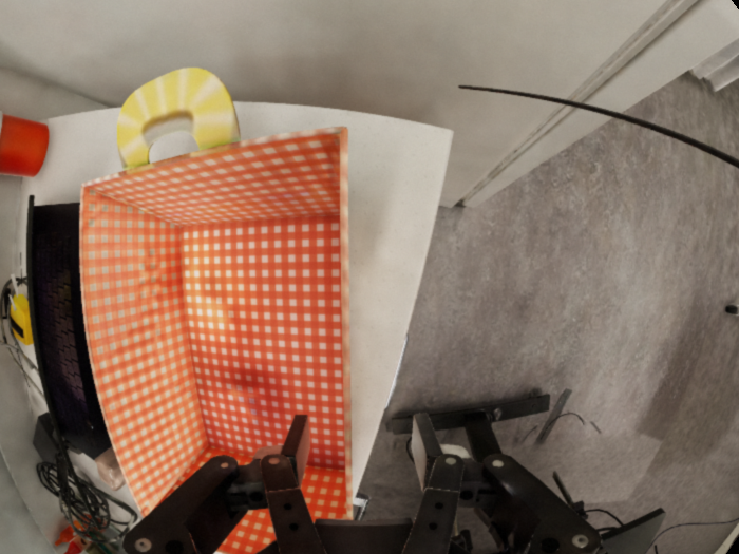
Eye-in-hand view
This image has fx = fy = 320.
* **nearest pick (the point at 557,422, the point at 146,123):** the point at 146,123
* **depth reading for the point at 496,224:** 103.9 cm
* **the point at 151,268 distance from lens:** 20.5 cm
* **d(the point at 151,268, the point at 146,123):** 12.4 cm
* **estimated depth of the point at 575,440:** 107.3 cm
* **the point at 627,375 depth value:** 101.9 cm
